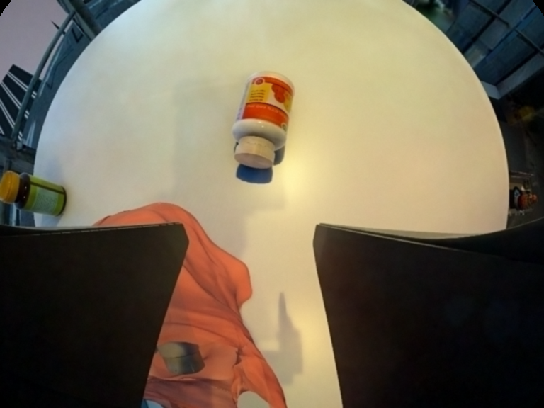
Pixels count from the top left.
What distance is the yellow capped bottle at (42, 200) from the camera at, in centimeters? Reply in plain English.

Close to 19.3 centimeters.

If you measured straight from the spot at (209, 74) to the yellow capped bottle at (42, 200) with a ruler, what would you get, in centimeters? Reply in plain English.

Straight line: 29.2 centimeters.

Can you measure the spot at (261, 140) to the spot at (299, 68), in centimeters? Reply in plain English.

Just about 15.3 centimeters.

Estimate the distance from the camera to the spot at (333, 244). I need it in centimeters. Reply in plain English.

Looks like 6.2 centimeters.

